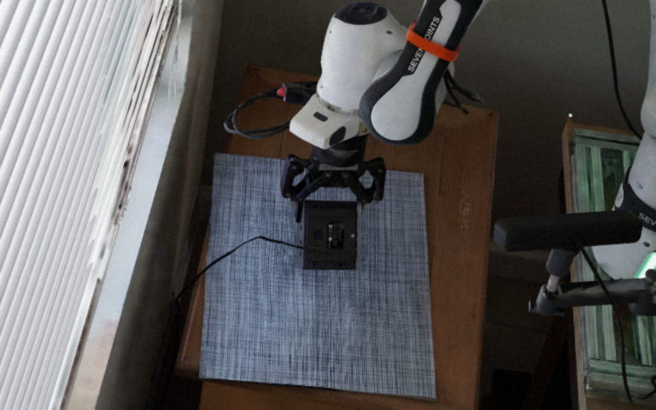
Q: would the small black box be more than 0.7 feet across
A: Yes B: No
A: B
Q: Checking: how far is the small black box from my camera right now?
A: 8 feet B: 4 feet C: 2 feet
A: A
